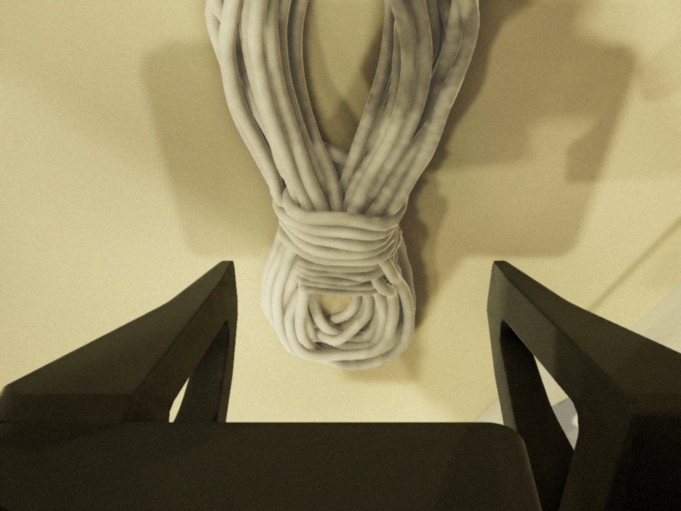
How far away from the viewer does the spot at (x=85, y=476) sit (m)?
roughly 0.094 m
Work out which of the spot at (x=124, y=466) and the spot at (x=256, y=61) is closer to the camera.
the spot at (x=124, y=466)
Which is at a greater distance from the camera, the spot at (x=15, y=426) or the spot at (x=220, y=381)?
the spot at (x=220, y=381)
